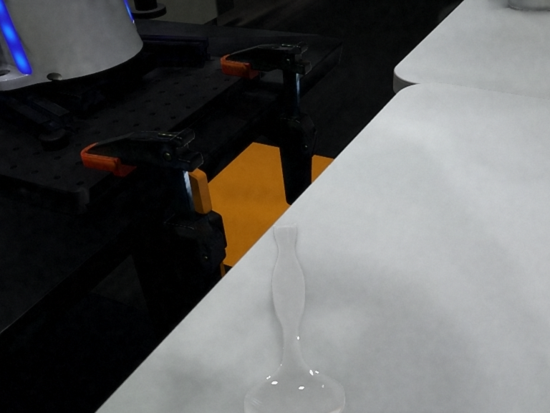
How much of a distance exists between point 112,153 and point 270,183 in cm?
142.9

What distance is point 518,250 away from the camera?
418 mm

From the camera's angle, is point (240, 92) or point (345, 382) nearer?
point (345, 382)

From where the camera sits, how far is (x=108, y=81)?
550 millimetres

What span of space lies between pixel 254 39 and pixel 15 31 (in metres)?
0.334

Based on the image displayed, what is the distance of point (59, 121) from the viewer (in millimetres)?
504

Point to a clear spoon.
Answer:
(284, 392)

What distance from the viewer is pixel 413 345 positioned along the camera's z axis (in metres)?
0.351

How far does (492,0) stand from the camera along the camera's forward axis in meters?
0.984

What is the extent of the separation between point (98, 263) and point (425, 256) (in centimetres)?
24.6

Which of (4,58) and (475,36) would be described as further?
(475,36)

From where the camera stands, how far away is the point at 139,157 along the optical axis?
0.439 metres

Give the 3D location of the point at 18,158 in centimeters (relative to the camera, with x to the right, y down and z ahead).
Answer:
(-22.2, -4.1, 48.7)

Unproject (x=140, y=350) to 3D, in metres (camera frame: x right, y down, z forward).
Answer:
(-0.278, 0.297, 1.145)

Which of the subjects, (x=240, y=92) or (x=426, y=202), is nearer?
(x=426, y=202)

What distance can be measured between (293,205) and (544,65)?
45.8 centimetres

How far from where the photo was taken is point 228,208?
1.773 metres

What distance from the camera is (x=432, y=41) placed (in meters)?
0.831
